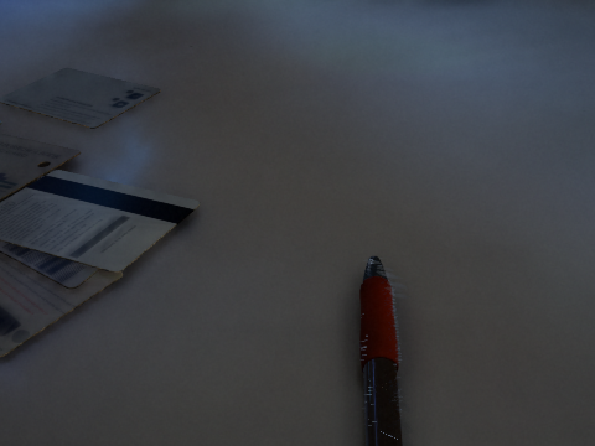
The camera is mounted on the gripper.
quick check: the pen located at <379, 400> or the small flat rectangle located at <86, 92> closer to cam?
the pen
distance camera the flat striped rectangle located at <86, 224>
280mm
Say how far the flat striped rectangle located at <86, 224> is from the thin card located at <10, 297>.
45mm
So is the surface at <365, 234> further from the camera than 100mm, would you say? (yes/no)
yes
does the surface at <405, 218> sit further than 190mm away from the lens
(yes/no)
yes
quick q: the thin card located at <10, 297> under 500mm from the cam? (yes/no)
yes
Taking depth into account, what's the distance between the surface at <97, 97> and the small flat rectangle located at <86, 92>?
12mm
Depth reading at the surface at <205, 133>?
353mm
